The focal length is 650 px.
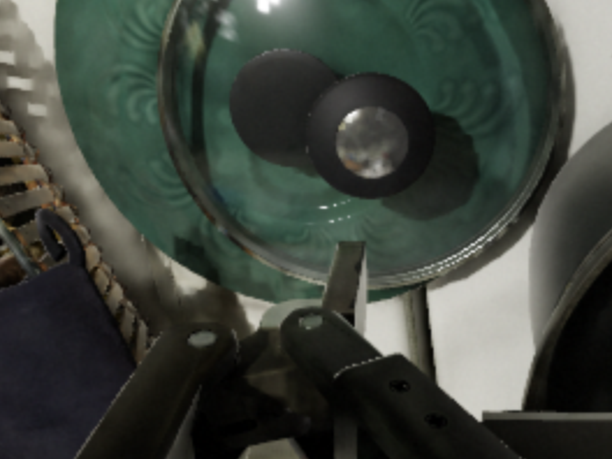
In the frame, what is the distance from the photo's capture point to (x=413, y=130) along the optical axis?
0.26m

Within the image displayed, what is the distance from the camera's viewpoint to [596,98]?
30.8 centimetres

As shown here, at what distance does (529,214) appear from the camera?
1.116 ft

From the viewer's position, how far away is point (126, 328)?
37.7 cm

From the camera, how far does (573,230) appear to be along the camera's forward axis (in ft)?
0.80

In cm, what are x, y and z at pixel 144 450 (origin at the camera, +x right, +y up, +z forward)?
(-2.0, -2.9, 8.9)

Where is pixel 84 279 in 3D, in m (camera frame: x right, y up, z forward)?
(-0.088, -0.021, 0.291)

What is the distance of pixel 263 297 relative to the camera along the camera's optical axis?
37.9 centimetres

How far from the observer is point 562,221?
10.34 inches

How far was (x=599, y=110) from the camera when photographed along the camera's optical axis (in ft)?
1.02

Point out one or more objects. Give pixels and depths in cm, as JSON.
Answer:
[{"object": "glass lid", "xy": [351, 107], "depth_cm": 25.6}]
